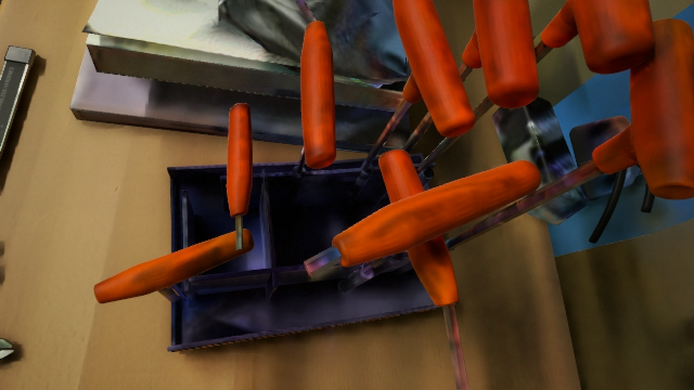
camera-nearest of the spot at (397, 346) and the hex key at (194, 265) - The hex key at (194, 265).
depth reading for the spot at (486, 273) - 35.5 cm.
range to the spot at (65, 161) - 29.6 cm.
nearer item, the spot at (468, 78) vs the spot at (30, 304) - The spot at (30, 304).
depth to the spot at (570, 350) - 35.1 cm.
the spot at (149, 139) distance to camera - 31.8 cm.
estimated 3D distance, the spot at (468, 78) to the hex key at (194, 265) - 35.7 cm.
